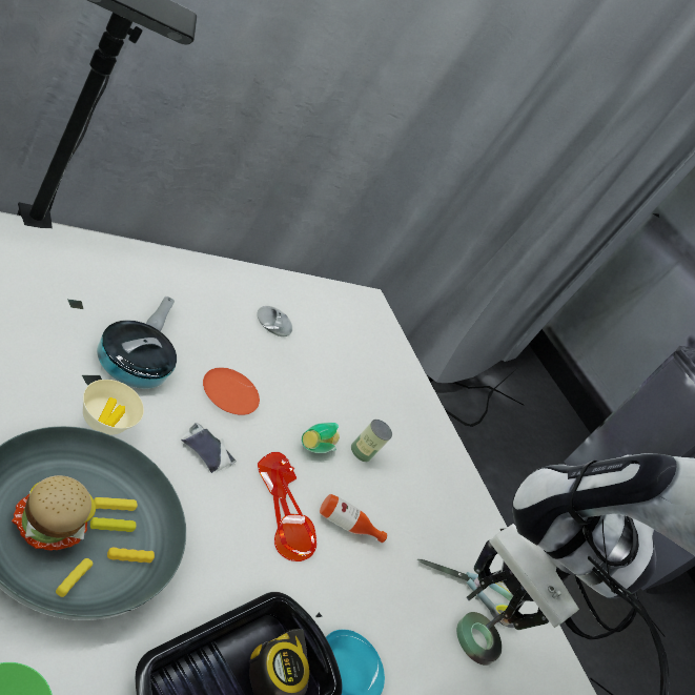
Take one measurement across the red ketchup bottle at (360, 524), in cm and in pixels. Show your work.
Real span ≈ 11.2 cm
Edge pixels: (322, 501), (385, 539)
Apparent span = √((385 - 322)² + (539 - 501)²) = 74 px
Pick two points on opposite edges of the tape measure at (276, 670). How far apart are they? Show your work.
Real span ≈ 7.0 cm
Edge pixels: (249, 674), (309, 666)
Apparent span = √((309 - 249)² + (674 - 666)²) = 61 px
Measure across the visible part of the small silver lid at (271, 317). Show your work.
Real span ≈ 7.4 cm
Edge pixels: (260, 307), (289, 335)
Apparent span = √((289 - 260)² + (335 - 307)²) = 40 px
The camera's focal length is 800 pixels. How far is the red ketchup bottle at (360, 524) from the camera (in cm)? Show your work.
Distance from the camera = focal length · real span / apparent span = 800 · 11.2 / 74 = 121.1 cm
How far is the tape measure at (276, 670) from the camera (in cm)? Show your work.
Distance from the camera = focal length · real span / apparent span = 800 · 7.0 / 61 = 91.8 cm
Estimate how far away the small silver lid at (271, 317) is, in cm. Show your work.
Distance from the camera = focal length · real span / apparent span = 800 · 7.4 / 40 = 148.0 cm
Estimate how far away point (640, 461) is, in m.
0.831
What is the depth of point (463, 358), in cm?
300.3
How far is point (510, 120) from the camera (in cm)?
221.7
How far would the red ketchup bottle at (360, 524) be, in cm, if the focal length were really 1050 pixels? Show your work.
Distance from the camera = focal length · real span / apparent span = 1050 · 11.2 / 74 = 158.9 cm
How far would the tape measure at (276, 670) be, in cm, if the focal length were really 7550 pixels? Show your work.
Distance from the camera = focal length · real span / apparent span = 7550 · 7.0 / 61 = 866.4 cm
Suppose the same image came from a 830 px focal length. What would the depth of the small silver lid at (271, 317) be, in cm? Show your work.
Distance from the camera = focal length · real span / apparent span = 830 · 7.4 / 40 = 153.6 cm
